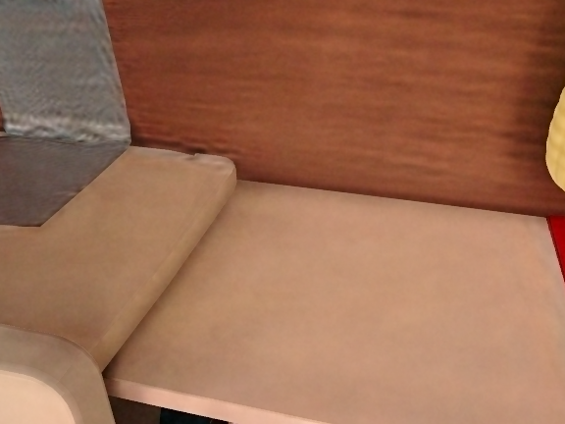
### Find the real distance, not the image one, between pixel <188, 350> and pixel <81, 155>.
Approximately 0.091 meters.

### What's the as-the-crow-flies distance from pixel <85, 398> to pixel <526, 139>?
Approximately 0.127 meters.

### quick check: pixel <526, 139> or pixel <272, 394> closer to cam?
Pixel <272, 394>.

